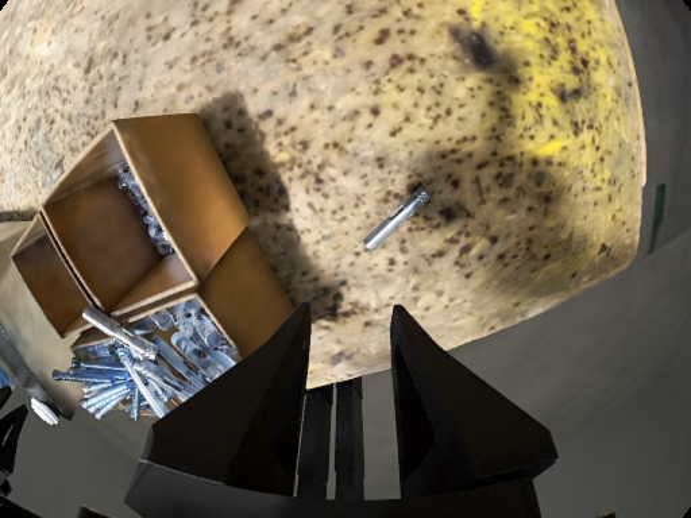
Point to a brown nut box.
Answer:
(116, 239)

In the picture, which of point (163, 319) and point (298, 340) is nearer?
point (298, 340)

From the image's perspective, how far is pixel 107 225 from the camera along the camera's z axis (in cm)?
19.9

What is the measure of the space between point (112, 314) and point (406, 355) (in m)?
0.220

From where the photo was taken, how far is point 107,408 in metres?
0.215

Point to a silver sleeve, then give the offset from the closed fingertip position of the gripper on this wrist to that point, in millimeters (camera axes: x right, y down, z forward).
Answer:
(389, 224), offset (35, -51, 135)

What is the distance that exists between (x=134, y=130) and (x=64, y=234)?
11.1 cm

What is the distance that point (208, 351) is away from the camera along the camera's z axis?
19.8 centimetres

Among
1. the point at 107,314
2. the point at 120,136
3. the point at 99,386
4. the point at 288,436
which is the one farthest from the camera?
the point at 99,386

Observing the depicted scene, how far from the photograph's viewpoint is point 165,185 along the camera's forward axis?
15.1 cm

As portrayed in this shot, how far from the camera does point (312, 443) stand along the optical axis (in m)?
0.612

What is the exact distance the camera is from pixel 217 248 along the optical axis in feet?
0.623

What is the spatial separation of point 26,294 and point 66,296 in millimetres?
129

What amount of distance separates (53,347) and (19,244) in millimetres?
242

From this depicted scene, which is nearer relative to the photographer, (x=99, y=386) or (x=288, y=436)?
(x=288, y=436)

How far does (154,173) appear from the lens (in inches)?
5.65

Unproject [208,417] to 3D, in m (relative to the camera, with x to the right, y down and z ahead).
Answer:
(-0.026, 0.030, 0.045)

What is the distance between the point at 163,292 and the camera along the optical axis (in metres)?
0.165

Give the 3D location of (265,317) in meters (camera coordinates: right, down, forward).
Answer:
(-0.067, 0.049, 0.236)

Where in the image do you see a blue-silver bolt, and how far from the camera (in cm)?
(93, 399), 19.8 cm
